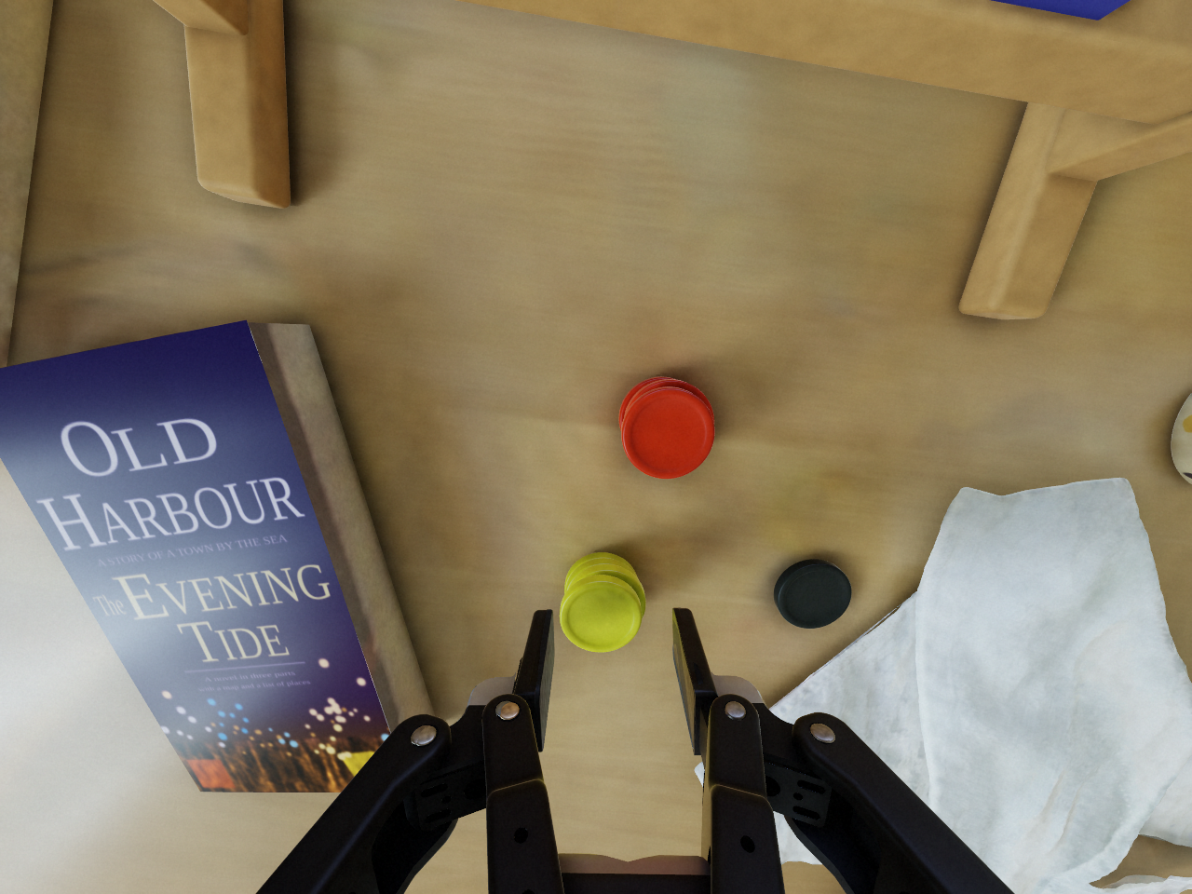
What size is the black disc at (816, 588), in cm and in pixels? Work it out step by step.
Physical span ~ 3.1 cm
Endpoints: (786, 620), (837, 568)
Apparent span = sqrt((837 - 786)**2 + (620 - 568)**2) = 73 px
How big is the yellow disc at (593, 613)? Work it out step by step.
Physical span ~ 3.1 cm
Endpoints: (559, 613), (641, 613)
Apparent span = 641 - 559 = 82 px
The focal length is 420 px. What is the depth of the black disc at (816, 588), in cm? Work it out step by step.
Distance = focal length * physical span / apparent span = 420 * 3.1 / 73 = 17.8 cm
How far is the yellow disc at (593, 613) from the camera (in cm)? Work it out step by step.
Distance = focal length * physical span / apparent span = 420 * 3.1 / 82 = 15.9 cm
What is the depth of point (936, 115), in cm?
13.9
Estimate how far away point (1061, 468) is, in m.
0.17
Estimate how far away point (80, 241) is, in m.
0.15
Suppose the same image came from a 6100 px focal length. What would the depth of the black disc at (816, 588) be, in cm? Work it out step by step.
Distance = focal length * physical span / apparent span = 6100 * 3.1 / 73 = 259.0 cm
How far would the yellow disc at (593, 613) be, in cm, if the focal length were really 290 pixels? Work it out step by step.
Distance = focal length * physical span / apparent span = 290 * 3.1 / 82 = 11.0 cm
